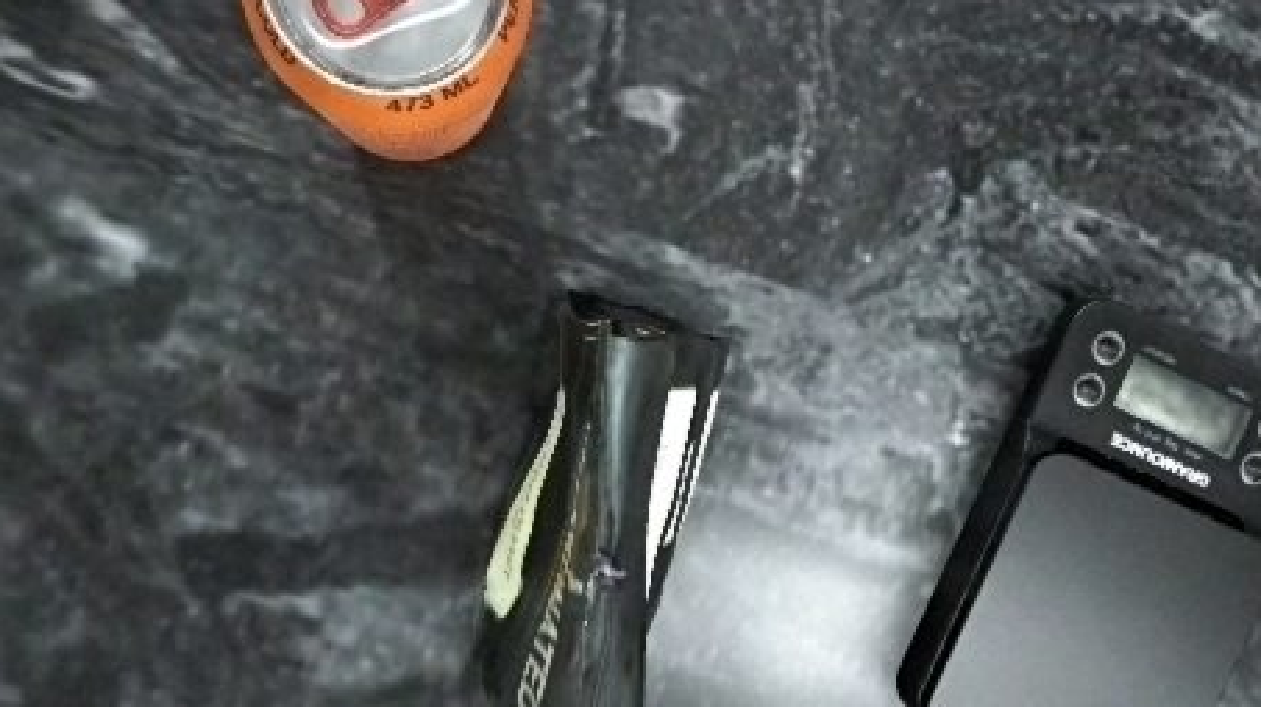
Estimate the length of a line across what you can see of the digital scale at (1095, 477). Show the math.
Real size ≈ 13.3 cm
Opposite edges: (977, 496), (1255, 621)
Size in the image = sqrt((1255 - 977)^2 + (621 - 496)^2) = 305 px
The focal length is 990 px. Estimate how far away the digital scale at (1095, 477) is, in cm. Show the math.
Distance = focal length * real size / size in the image = 990 * 13.3 / 305 = 43.2 cm
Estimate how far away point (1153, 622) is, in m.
0.413
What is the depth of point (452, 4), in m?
0.222
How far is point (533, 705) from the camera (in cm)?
26.7
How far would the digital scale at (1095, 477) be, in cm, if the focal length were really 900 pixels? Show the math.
Distance = focal length * real size / size in the image = 900 * 13.3 / 305 = 39.2 cm
